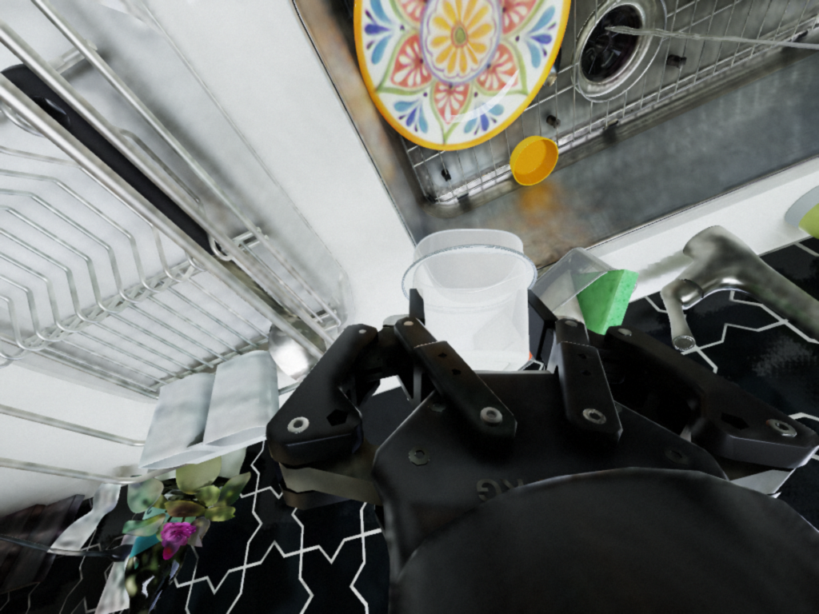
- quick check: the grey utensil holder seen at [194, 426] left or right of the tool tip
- left
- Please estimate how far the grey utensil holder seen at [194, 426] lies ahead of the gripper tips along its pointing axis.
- 0.085 m
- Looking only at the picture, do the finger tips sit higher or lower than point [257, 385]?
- higher
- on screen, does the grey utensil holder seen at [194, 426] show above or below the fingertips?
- below
